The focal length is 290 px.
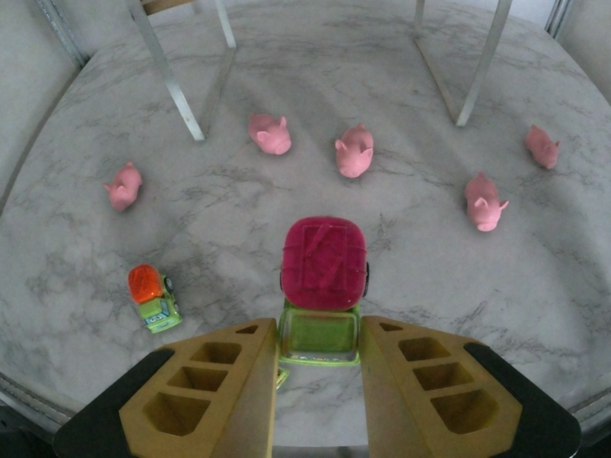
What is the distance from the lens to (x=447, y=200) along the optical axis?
0.236 metres

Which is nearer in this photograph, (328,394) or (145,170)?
(328,394)

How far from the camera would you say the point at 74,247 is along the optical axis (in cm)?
25.1

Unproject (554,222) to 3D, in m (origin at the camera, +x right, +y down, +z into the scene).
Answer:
(0.250, -0.007, 0.215)

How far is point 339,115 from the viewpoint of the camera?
0.946 feet

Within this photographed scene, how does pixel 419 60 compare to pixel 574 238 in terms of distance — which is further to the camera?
pixel 419 60

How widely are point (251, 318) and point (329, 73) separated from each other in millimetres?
295

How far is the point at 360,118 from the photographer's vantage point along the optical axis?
0.285 m

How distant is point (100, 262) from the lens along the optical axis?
0.240 m

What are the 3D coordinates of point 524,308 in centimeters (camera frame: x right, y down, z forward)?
(18.3, 6.6, 18.8)

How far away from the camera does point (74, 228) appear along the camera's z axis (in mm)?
262

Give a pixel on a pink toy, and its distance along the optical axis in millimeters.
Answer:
[542,155], 232 millimeters

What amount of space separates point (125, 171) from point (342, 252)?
0.268 m

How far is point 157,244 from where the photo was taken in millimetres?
242

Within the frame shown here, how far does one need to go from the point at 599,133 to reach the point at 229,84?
0.559 m

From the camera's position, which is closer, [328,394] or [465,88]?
[328,394]

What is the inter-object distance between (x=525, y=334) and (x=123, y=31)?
2.892ft

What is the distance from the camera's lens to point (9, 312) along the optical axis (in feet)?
0.730
